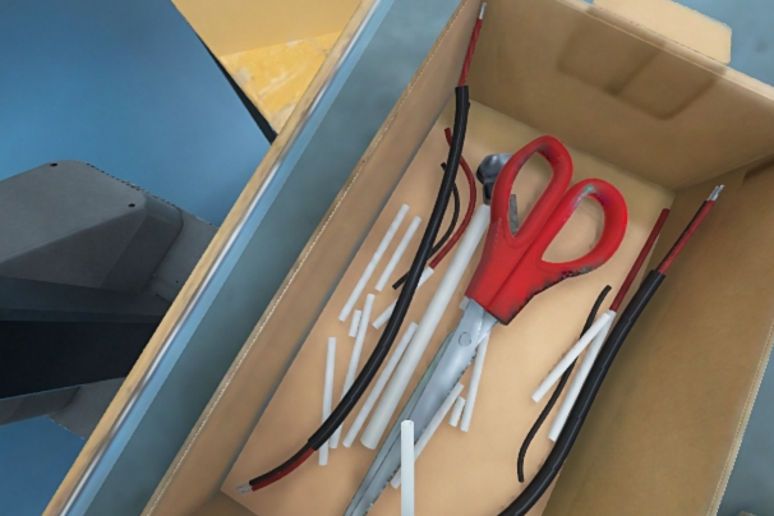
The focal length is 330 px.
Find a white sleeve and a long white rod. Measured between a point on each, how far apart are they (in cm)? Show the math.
White sleeve: at (374, 262), depth ~ 14.8 cm
Long white rod: at (385, 404), depth ~ 13.4 cm
Gap in the image plane ~ 5.9 cm
Depth gap = 14.8 - 13.4 = 1.4 cm
Total distance = sqrt(gap in the image plane**2 + depth gap**2) = sqrt(5.9**2 + 1.4**2) = 6.1 cm
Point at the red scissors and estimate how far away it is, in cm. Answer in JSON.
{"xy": [508, 270], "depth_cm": 13.5}
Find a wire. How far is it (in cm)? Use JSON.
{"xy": [454, 164], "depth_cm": 14.7}
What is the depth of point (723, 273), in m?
0.114
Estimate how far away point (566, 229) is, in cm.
15.4
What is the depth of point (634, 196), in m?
0.157
